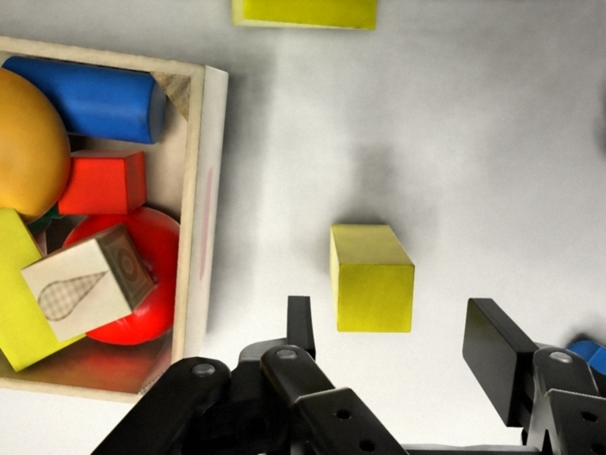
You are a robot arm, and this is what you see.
(1) Give me the range from the camera to the small red block at (84, 191).
A. 4.3 inches
B. 8.3 inches
Solution: B
(2) I want the one farther from the camera, the wooden block at (103, 263) or the surface at (517, 264).
A. the wooden block at (103, 263)
B. the surface at (517, 264)
Solution: B
(3) Tell me how far into the scene the yellow block at (367, 278) sits, measured from the camera.
A. 13.0 inches
B. 7.6 inches
C. 4.4 inches
Solution: B
(4) Quick one: depth of the surface at (257, 314)?
A. 7.1 inches
B. 10.3 inches
Solution: B
(5) From where the camera is, is the surface at (479, 342) the more distant one compared to the surface at (422, 118)?
A. No
B. Yes
Solution: A
(6) What depth does the camera see the surface at (586, 183) at?
A. 9.7 inches
B. 2.4 inches
C. 1.2 inches
D. 4.8 inches
Solution: A
(7) Kindly provide the distance between the yellow block at (367, 278) and the small red block at (84, 191).
A. 4.8 inches
B. 10.4 inches
Solution: A
